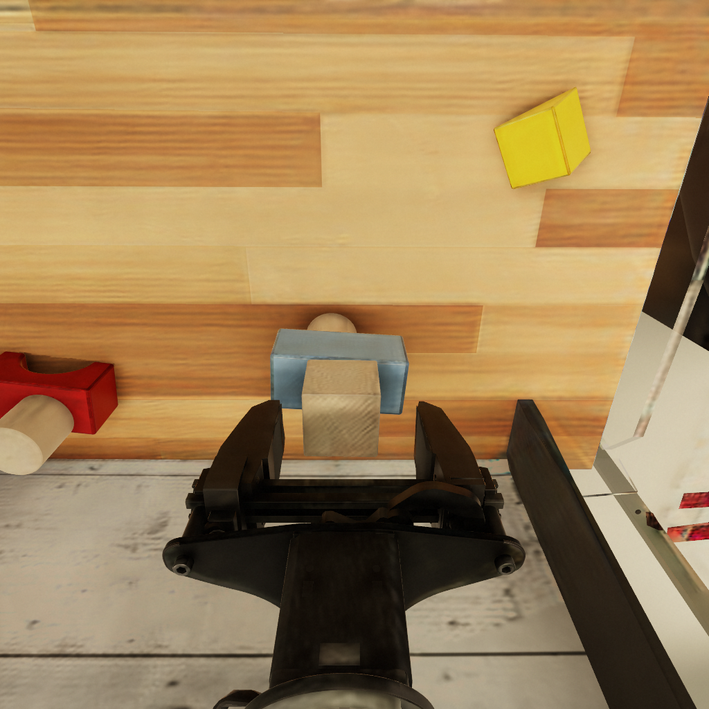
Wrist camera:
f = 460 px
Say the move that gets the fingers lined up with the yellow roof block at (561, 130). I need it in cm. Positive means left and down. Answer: (-8.9, -10.5)
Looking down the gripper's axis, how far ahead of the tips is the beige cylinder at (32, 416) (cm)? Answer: 3.2
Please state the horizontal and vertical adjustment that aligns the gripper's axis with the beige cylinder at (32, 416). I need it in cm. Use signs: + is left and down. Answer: (+15.4, +1.9)
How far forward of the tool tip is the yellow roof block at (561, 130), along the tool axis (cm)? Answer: 5.9
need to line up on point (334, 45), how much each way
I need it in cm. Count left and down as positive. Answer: (+0.5, -13.7)
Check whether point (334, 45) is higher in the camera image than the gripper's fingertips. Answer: yes
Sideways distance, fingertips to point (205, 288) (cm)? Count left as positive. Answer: +7.6
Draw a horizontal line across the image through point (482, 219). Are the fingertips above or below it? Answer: below
